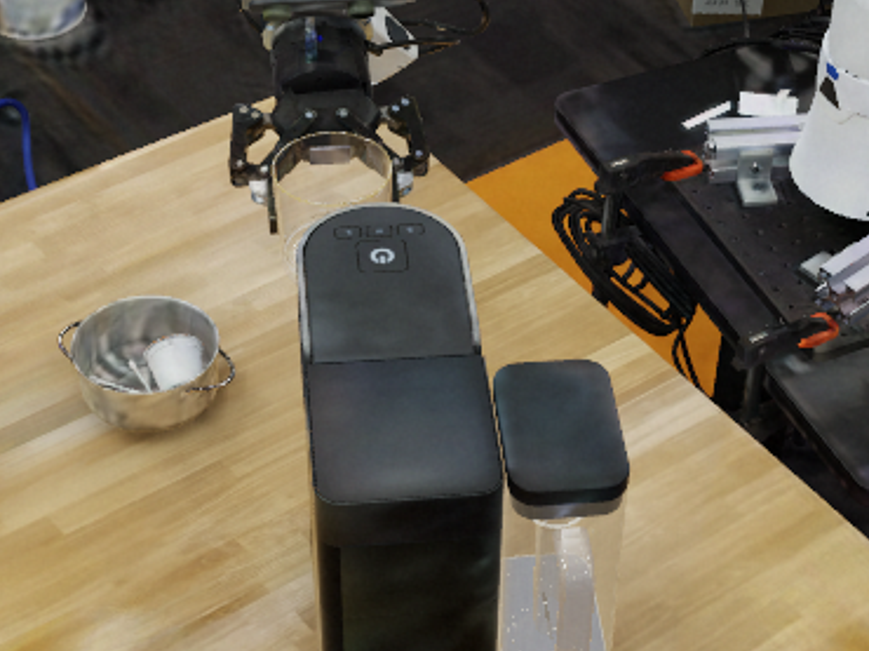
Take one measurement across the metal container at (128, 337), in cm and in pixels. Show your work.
Actual size: about 12.3 cm
Opposite edges: (82, 394), (218, 329)
Apparent size = sqrt((218 - 82)^2 + (394 - 329)^2) = 151 px
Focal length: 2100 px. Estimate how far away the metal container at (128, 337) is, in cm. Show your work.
Distance = focal length * actual size / apparent size = 2100 * 12.3 / 151 = 171.1 cm
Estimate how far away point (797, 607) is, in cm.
168.2
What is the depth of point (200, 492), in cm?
171.4
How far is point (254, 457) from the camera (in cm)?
174.7
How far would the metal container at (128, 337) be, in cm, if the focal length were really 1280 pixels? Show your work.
Distance = focal length * actual size / apparent size = 1280 * 12.3 / 151 = 104.3 cm
